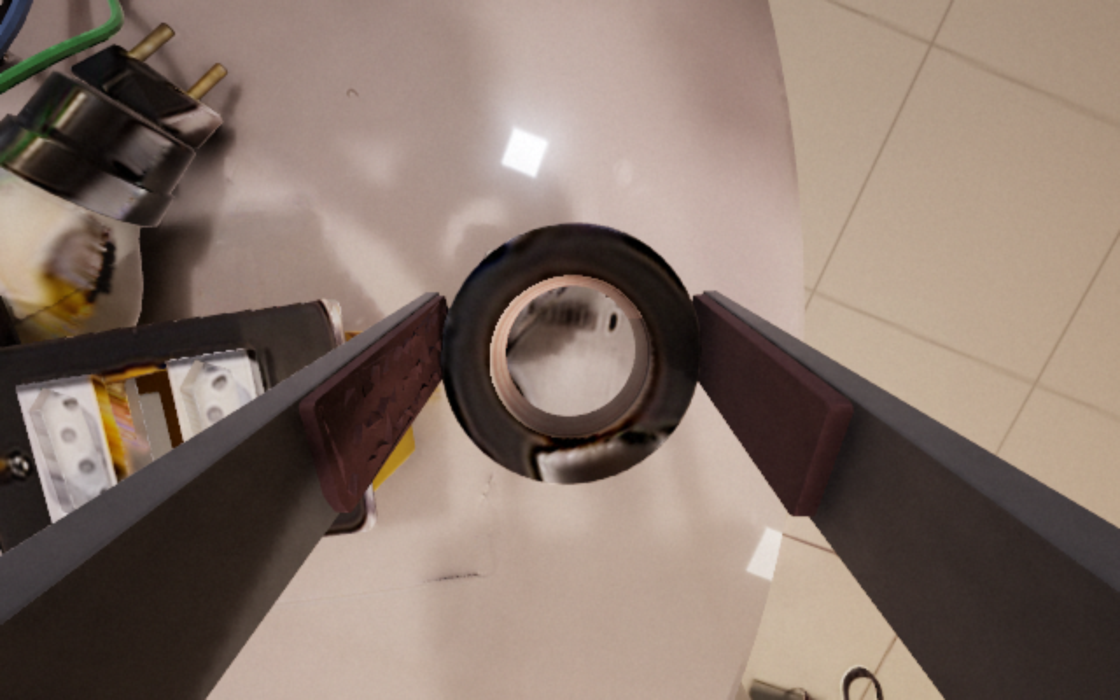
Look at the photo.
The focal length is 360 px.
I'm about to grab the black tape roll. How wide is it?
about 6.3 centimetres

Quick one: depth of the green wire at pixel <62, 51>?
about 11.3 centimetres

